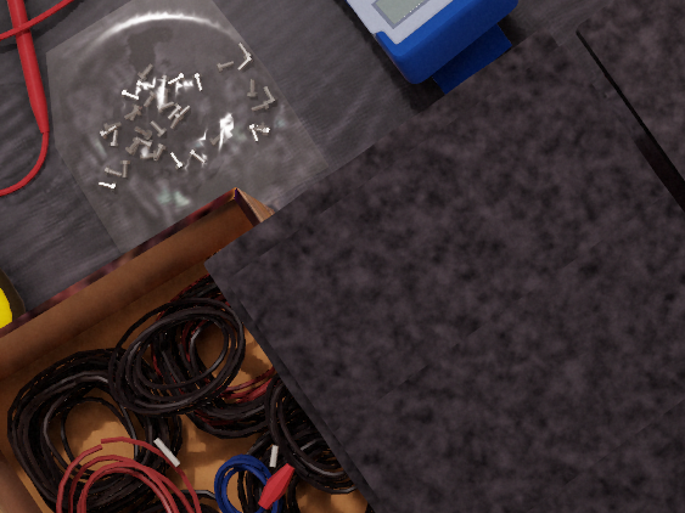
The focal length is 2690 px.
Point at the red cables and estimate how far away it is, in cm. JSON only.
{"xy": [105, 468], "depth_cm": 133.1}
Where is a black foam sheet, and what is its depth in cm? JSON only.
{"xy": [475, 360], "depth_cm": 123.9}
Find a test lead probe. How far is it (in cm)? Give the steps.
Pixel: (34, 88)
Edges: (22, 31), (45, 132)
Size in pixels = √((45 - 22)² + (132 - 31)²) = 104 px
Actual size ≈ 5.4 cm
Distance from the camera = focal length × actual size / size in pixels = 2690 × 5.4 / 104 = 139.7 cm
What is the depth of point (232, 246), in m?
1.26
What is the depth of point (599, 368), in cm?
124.0
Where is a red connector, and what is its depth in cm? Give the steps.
Pixel: (279, 484)
Edges: (214, 481), (283, 502)
Size in pixels = √((283 - 214)² + (502 - 481)²) = 72 px
Actual size ≈ 3.7 cm
Distance from the camera = focal length × actual size / size in pixels = 2690 × 3.7 / 72 = 138.2 cm
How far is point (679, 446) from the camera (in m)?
1.24
